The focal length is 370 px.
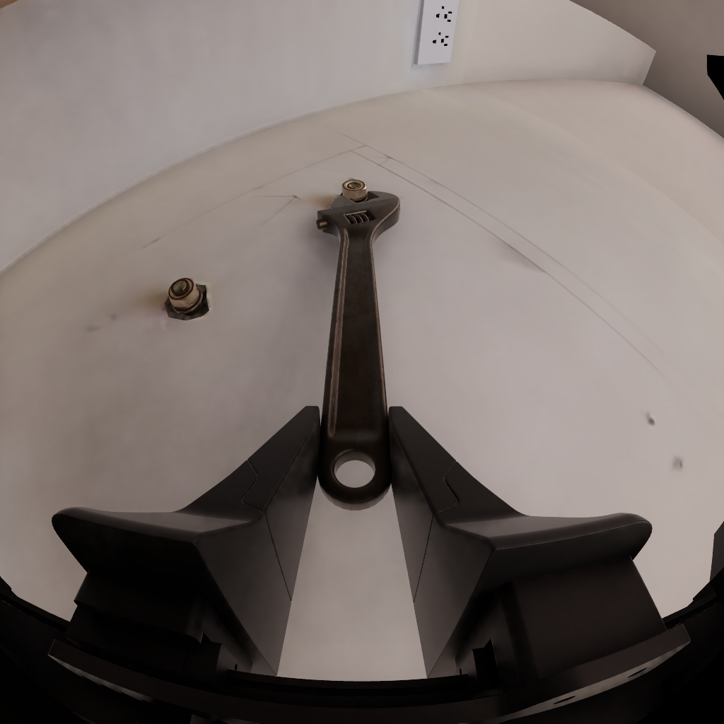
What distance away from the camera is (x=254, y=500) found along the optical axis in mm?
65

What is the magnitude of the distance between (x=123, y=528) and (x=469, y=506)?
0.188 ft

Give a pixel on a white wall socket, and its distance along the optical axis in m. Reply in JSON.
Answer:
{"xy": [435, 49], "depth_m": 0.364}

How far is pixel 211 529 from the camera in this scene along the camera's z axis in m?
0.044

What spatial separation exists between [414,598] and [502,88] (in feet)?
2.232

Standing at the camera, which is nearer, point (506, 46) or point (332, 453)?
point (332, 453)

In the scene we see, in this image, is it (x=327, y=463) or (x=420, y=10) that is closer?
(x=327, y=463)

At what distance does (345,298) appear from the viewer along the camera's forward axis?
0.153 m

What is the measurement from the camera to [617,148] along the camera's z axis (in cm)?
39.1

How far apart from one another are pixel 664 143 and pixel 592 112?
193mm

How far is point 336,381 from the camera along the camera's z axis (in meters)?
0.122

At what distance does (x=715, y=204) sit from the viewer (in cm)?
36.1

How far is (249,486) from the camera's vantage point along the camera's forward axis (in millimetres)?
70

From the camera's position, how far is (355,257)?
6.88 inches

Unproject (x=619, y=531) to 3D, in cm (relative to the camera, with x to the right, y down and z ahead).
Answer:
(3.5, 2.3, 3.9)

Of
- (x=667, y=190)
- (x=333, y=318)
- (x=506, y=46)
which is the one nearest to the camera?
(x=333, y=318)

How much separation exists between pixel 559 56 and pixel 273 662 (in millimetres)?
984

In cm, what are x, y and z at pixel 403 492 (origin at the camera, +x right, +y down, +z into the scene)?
(1.0, 3.2, 8.7)

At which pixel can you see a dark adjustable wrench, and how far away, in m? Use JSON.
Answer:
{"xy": [350, 374], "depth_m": 0.125}
